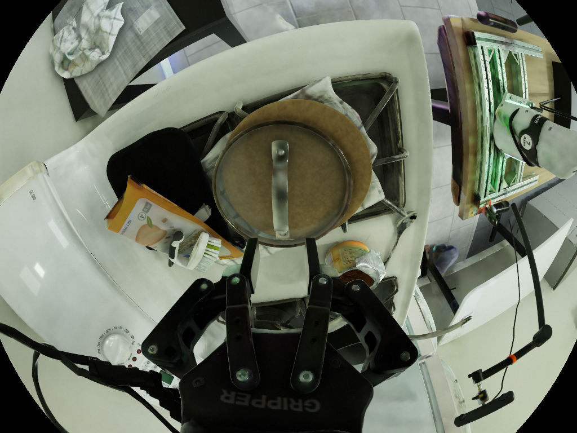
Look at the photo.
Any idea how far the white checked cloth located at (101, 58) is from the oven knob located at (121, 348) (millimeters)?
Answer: Approximately 587 millimeters.
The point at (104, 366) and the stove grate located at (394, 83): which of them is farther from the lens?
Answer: the stove grate located at (394, 83)
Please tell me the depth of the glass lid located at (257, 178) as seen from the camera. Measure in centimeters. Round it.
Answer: 23 centimeters, roughly.
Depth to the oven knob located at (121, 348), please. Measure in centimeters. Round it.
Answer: Maybe 21 centimeters.
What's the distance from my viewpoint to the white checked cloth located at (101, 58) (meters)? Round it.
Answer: Around 0.26 meters.
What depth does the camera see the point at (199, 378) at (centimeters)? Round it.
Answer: Estimated at 7 centimeters.
